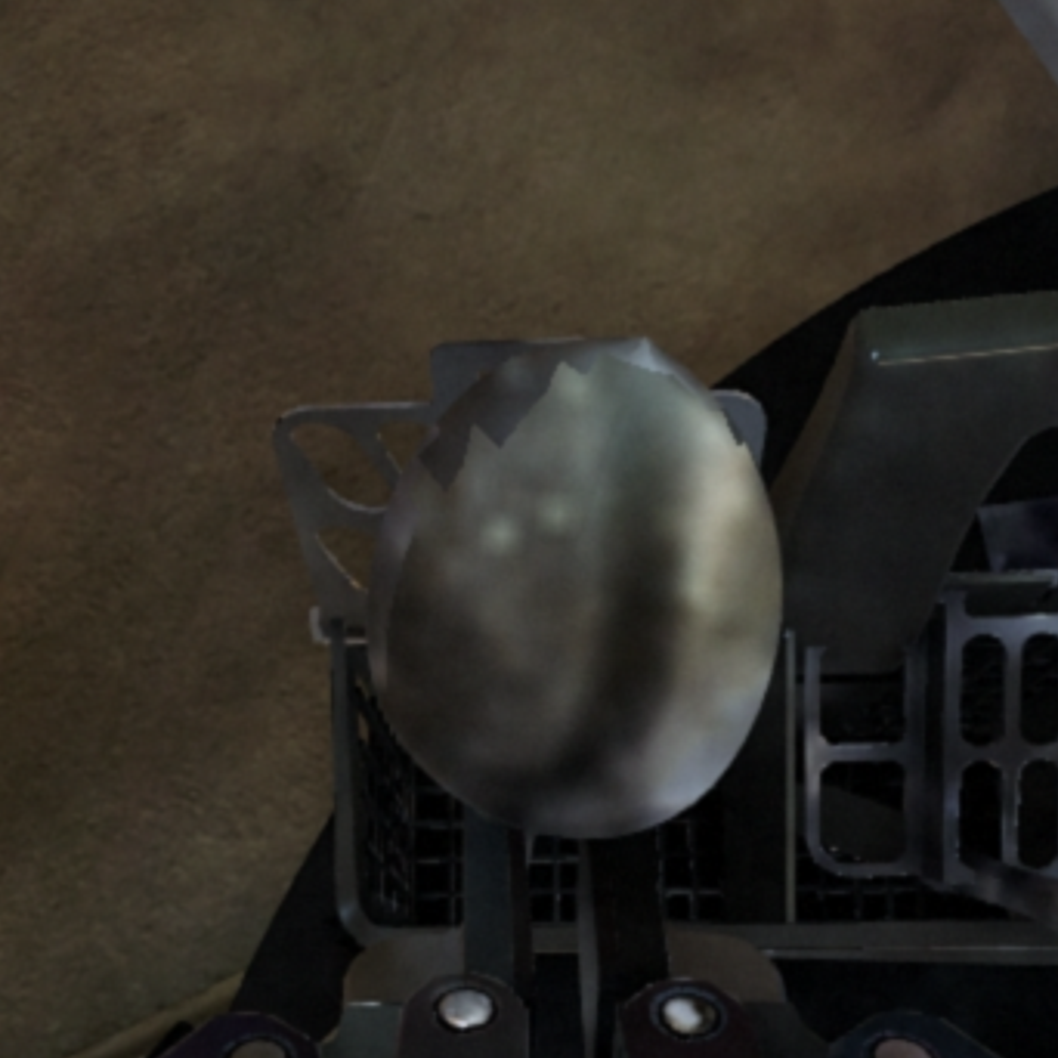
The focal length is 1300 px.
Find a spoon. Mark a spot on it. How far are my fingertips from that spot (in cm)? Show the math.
Where the fingertips would meet: at (549, 841), depth ≈ 16.3 cm
Spoon: at (555, 586), depth ≈ 10.9 cm
Ahead = object depth − fingertip depth = 10.9 − 16.3 = -5.4 cm
Right of the fingertips ≈ -0.3 cm
Down from the fingertips ≈ -2.6 cm
Total distance = √(ahead² + right² + down²) = √((-5.4)² + (-0.3)² + (-2.6)²) = 6.0 cm
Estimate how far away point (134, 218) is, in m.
1.33
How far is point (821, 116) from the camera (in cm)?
129.7
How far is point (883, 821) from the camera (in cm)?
32.8
